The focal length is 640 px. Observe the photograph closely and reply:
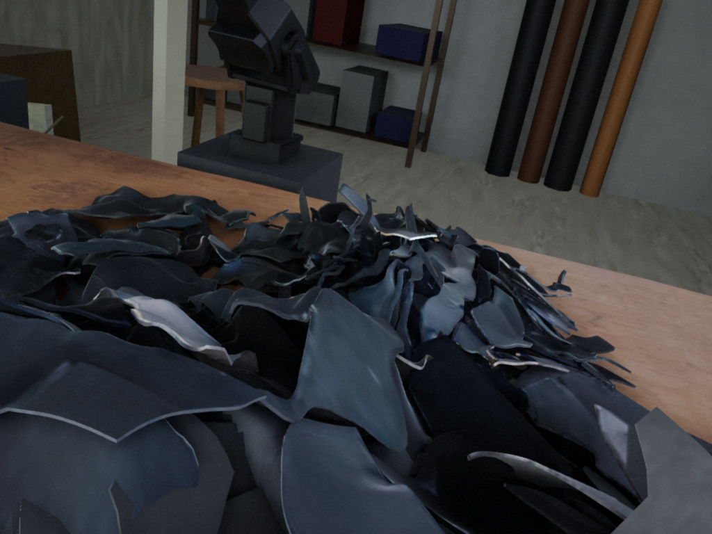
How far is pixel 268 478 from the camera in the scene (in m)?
0.203

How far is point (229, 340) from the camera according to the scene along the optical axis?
25.5 centimetres

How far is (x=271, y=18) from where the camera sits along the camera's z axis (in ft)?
2.011

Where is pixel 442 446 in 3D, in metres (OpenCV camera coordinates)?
(0.033, 0.068, 0.242)

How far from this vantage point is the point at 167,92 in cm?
178.7

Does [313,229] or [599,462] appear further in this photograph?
[313,229]

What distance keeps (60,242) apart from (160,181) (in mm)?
194

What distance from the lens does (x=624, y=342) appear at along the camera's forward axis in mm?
442

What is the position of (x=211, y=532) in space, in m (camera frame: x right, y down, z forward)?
(-0.041, 0.074, 0.180)

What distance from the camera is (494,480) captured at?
0.789 feet

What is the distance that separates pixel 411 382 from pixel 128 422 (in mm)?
130

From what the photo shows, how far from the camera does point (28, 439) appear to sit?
170mm

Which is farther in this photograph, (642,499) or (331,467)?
(642,499)

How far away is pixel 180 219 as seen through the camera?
1.512 feet

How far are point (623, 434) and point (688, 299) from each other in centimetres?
30.7

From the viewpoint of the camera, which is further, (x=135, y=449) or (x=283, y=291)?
(x=283, y=291)

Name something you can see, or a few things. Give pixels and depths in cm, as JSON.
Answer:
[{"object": "long pale scrap", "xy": [164, 316], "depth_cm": 23.7}]

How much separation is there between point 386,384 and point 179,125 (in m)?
1.796
